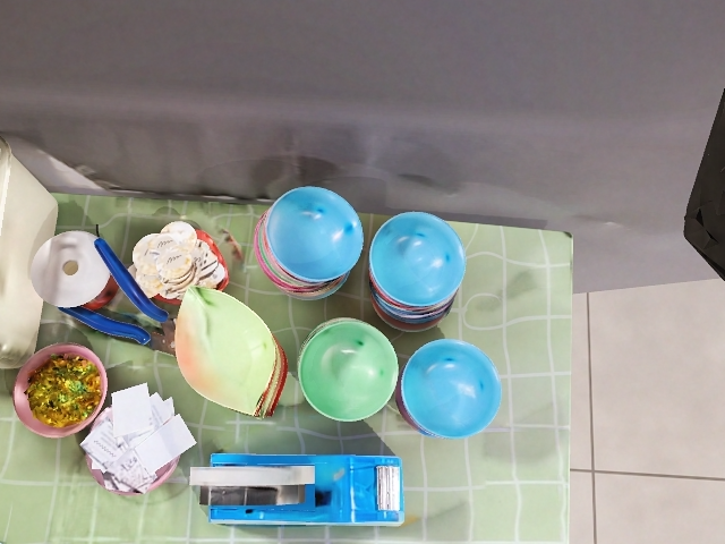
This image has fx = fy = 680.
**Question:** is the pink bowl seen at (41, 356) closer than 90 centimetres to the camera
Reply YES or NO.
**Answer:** YES

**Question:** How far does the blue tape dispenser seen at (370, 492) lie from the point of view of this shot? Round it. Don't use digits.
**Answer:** fifty-two centimetres

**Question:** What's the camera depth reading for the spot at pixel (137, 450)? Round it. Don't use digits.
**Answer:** fifty-seven centimetres

